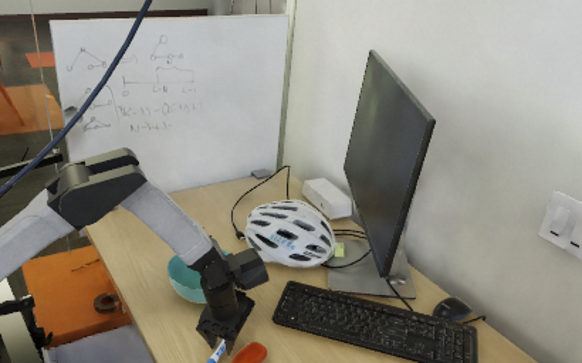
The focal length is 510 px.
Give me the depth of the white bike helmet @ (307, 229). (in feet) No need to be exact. 4 feet
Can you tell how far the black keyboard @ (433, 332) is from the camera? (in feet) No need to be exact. 4 feet
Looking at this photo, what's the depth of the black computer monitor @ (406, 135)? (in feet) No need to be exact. 3 feet
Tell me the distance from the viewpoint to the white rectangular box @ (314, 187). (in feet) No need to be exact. 5 feet
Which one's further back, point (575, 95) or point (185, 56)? Point (185, 56)
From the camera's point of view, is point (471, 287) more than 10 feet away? No
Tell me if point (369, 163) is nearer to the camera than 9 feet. Yes
